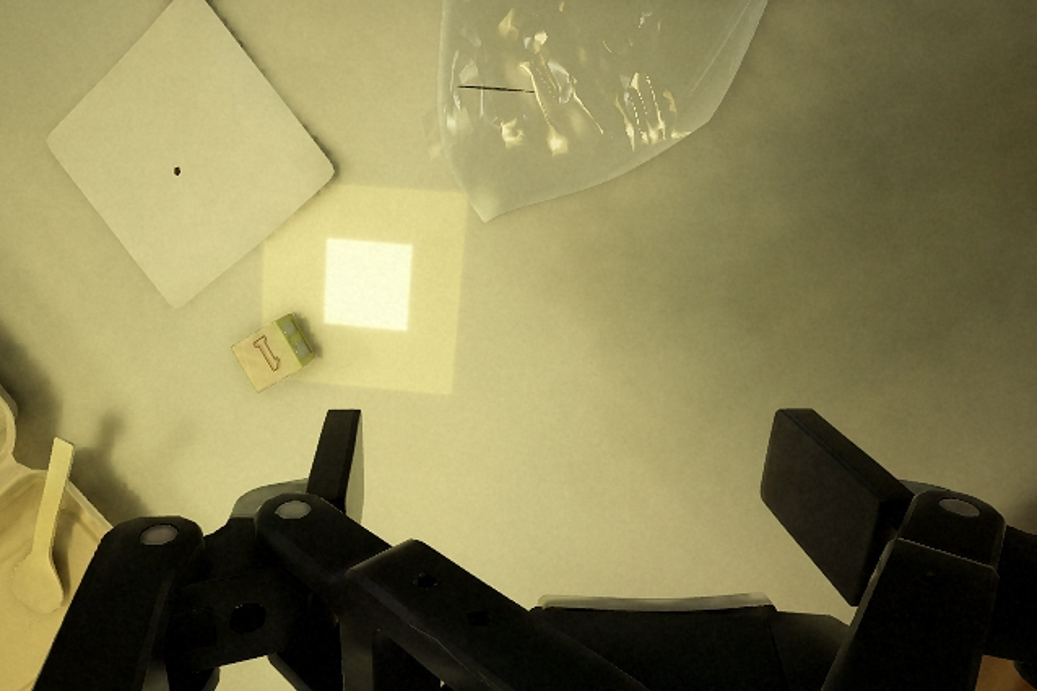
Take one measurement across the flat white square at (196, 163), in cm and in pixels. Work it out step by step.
Actual size ≈ 12.2 cm
Edge pixels: (117, 63), (259, 243)
Size in the image = √((259 - 117)² + (243 - 63)²) = 229 px
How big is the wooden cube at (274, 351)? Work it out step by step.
Actual size ≈ 4.1 cm
Edge pixels: (243, 371), (303, 335)
Size in the image = √((303 - 243)² + (371 - 335)²) = 70 px
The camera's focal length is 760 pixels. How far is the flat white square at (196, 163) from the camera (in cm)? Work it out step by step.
Distance from the camera = focal length × actual size / size in the image = 760 × 12.2 / 229 = 40.5 cm
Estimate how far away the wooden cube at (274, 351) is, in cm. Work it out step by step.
Distance from the camera = focal length × actual size / size in the image = 760 × 4.1 / 70 = 44.5 cm
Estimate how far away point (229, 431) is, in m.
0.455
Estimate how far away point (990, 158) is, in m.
0.377
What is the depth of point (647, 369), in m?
0.420
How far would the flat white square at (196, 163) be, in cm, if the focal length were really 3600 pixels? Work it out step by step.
Distance from the camera = focal length × actual size / size in the image = 3600 × 12.2 / 229 = 191.8 cm
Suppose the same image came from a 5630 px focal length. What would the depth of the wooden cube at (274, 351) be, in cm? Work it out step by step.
Distance from the camera = focal length × actual size / size in the image = 5630 × 4.1 / 70 = 329.8 cm
